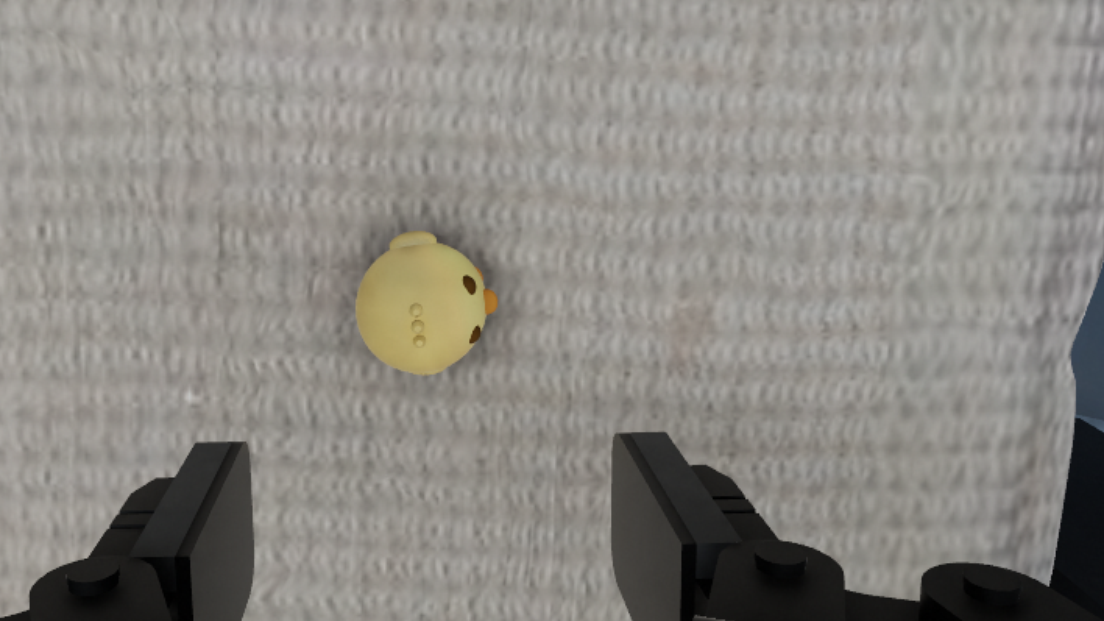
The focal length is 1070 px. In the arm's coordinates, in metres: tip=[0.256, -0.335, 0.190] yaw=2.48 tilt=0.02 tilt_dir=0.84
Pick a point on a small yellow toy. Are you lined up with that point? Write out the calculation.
Small yellow toy: at (424, 289)
Going straight down, the gripper lands at: (425, 307)
Error right in the picture ≈ 0.001 m
Error up in the picture ≈ 0.004 m
Picture right, in the arm's axes = (cos(yaw), sin(yaw)) = (cos(2.48), sin(2.48)) = (-0.789, 0.614)
Picture up, in the arm's axes = (-sin(yaw), cos(yaw)) = (-0.614, -0.789)
Move = error right × picture right + error up × picture up = 0.001 × (-0.789, 0.614) + 0.004 × (-0.614, -0.789) = (-0.003, -0.003) m
Target = tip + move = (0.256, -0.335) + (-0.003, -0.003) = (0.253, -0.338) m
Distance to move = √((-0.003)² + (-0.003)²) = 0.004 m
Lined up (within 0.02 m)? 0.004 < 0.02, so yes
